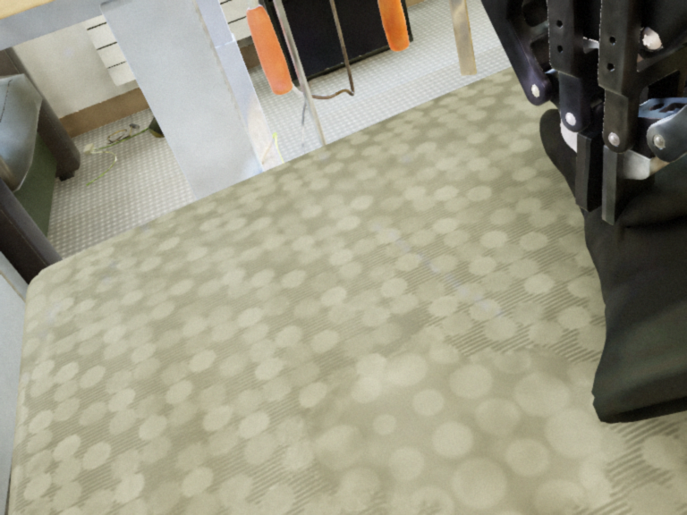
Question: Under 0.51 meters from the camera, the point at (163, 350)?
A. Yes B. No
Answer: A

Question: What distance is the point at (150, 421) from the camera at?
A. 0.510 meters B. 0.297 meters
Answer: B

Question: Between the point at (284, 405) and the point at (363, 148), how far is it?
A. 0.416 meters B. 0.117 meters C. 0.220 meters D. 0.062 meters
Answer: C

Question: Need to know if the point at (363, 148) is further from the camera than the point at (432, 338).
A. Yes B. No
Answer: A

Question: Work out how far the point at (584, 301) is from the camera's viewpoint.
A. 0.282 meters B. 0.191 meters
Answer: A

